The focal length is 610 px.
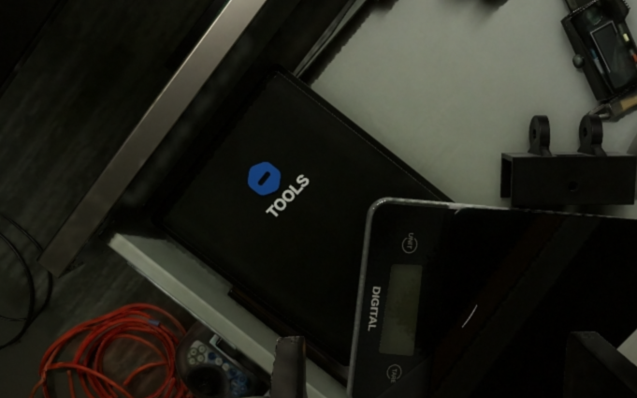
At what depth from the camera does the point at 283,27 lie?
1.384 ft

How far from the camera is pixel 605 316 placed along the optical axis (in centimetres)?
40.6

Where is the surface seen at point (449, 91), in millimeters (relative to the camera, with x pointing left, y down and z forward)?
(-89, -73, 419)

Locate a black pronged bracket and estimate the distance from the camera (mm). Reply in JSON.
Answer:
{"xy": [599, 169], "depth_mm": 385}

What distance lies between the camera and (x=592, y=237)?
396 millimetres

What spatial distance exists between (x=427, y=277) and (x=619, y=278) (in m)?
0.126

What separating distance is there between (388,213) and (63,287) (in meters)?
1.110

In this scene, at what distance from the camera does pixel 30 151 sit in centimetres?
127.4

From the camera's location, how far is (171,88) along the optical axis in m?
0.359

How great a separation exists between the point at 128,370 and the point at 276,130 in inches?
42.98

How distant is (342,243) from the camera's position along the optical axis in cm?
41.1

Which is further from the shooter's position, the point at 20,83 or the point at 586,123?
the point at 20,83

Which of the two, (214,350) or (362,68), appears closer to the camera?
(362,68)

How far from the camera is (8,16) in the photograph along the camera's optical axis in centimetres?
41.4

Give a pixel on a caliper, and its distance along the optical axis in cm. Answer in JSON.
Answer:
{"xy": [613, 40], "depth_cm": 39.2}

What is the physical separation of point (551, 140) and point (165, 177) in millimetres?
272

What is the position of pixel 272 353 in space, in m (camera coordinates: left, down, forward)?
(0.030, 0.101, 0.402)

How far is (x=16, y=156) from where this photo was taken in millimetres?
1278
